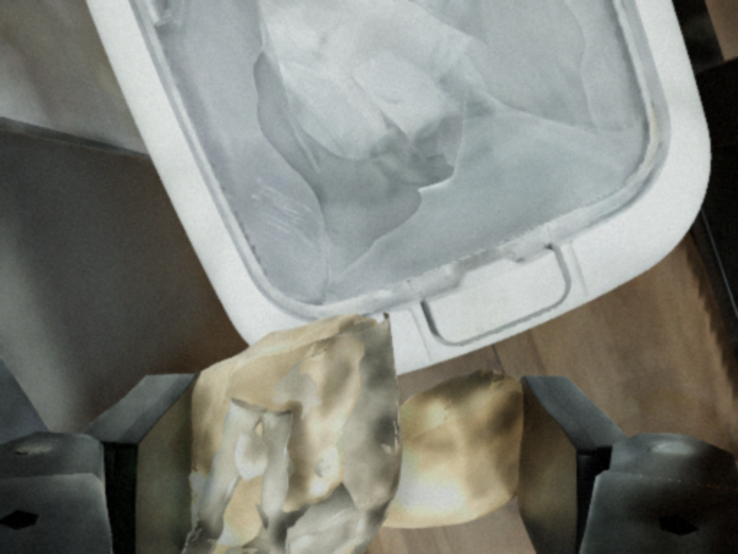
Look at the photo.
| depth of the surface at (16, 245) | 39.6 cm |
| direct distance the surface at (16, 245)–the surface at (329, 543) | 33.0 cm |
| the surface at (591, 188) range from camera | 53.2 cm |
